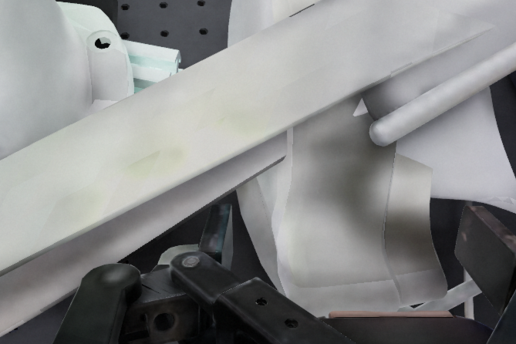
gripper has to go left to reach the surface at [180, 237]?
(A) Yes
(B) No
A
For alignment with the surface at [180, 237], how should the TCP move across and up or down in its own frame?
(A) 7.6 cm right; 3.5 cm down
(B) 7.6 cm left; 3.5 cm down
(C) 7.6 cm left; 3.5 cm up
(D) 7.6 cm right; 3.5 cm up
B
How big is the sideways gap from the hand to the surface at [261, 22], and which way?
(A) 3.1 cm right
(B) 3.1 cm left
B
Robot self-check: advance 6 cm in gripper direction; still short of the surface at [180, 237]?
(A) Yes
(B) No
B
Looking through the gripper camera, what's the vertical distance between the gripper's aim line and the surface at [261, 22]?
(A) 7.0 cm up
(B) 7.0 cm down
A
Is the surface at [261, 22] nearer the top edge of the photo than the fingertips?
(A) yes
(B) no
A
